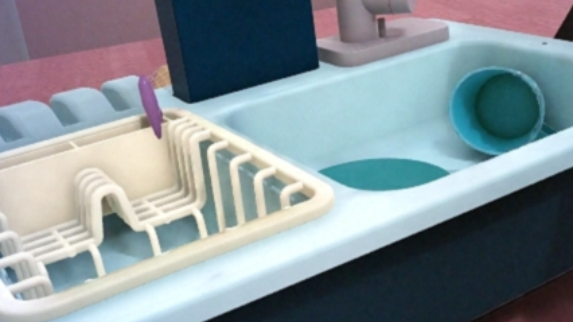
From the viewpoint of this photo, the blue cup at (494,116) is 52 cm away.
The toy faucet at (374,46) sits 52 cm from the camera.
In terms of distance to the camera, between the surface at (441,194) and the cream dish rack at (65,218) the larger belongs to the cream dish rack at (65,218).
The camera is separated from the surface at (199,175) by 43 cm.
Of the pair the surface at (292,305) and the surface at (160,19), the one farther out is the surface at (160,19).
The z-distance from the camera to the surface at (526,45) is 52 cm.
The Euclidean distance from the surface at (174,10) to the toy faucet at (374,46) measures 13 cm.
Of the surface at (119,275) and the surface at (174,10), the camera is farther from the surface at (174,10).
